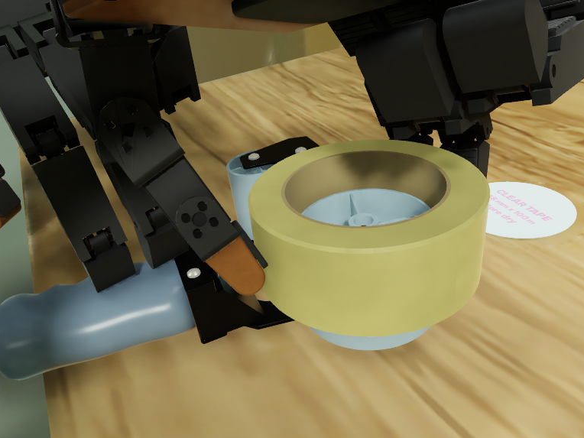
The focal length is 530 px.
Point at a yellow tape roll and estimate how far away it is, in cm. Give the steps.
Pixel: (300, 271)
Edge pixels: (253, 238), (484, 238)
Span in pixels = 484 − 253 = 231 px
True span ≈ 10.2 cm
Distance = focal length × true span / span in pixels = 530 × 10.2 / 231 = 23.4 cm
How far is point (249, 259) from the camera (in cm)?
23.5
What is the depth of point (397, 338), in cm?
26.4
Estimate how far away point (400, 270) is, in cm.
21.6
